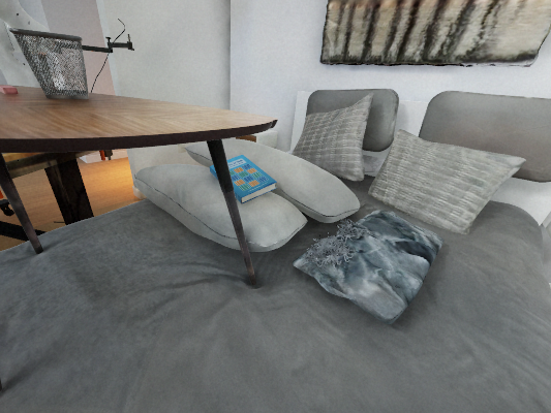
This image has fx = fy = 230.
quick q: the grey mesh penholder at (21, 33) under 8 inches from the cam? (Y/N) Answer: N
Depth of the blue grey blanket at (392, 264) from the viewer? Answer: 27.3 inches
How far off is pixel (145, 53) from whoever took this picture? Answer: 68.3 inches
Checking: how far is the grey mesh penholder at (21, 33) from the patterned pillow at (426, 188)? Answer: 57.1 inches
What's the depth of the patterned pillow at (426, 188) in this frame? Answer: 47.1 inches
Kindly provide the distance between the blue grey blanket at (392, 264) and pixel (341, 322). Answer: 8.9 inches
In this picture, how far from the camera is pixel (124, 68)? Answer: 65.4 inches
